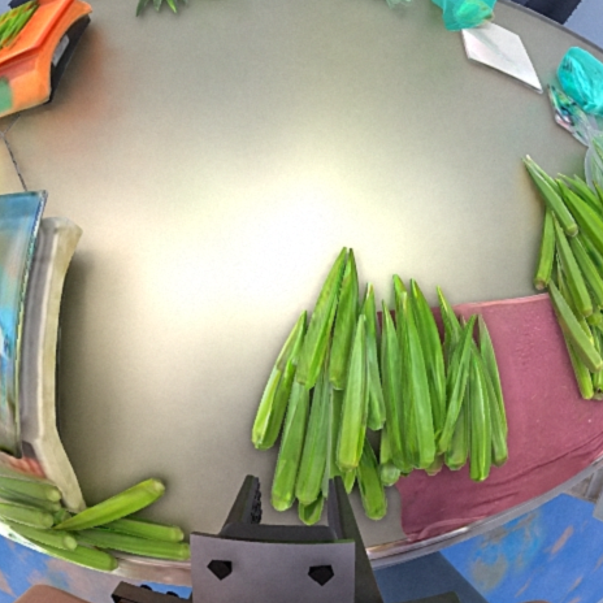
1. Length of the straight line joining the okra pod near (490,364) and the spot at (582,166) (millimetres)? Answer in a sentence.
The actual distance between the okra pod near (490,364) and the spot at (582,166) is close to 452 mm.
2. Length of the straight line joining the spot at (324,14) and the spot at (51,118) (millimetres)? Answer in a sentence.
The actual distance between the spot at (324,14) and the spot at (51,118) is close to 502 mm.
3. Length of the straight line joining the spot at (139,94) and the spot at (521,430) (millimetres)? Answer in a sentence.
The actual distance between the spot at (139,94) and the spot at (521,430) is close to 687 mm.
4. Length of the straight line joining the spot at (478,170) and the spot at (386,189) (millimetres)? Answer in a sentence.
The actual distance between the spot at (478,170) and the spot at (386,189) is close to 151 mm.
